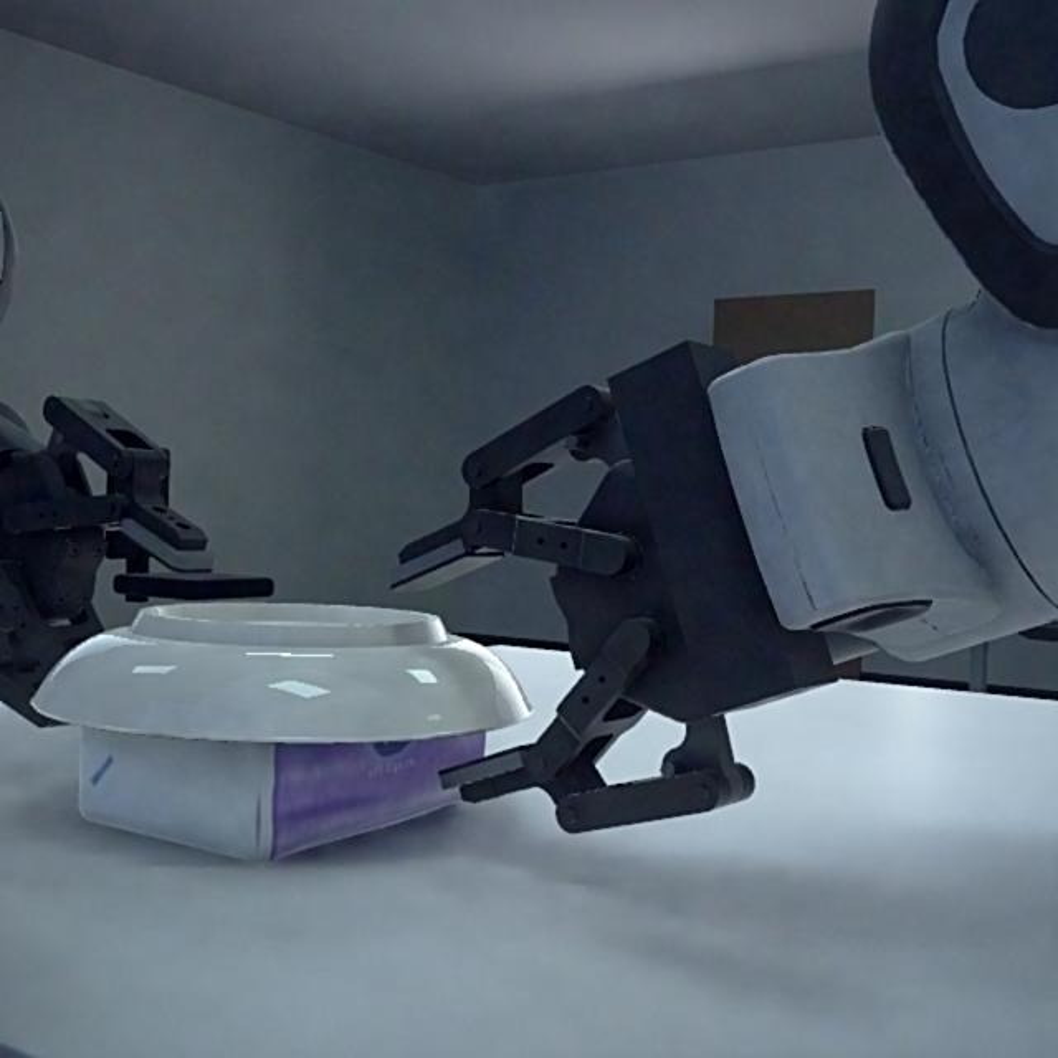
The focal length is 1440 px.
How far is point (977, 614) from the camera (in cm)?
36.4
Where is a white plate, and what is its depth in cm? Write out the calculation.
Position in the image: (438, 678)
Edges: (49, 673), (512, 673)
Size in pixels = 512 - 49 = 463 px
Actual size ≈ 16.1 cm
Distance = focal length × actual size / size in pixels = 1440 × 16.1 / 463 = 50.1 cm
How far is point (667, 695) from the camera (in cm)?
43.6
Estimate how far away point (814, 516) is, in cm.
33.0
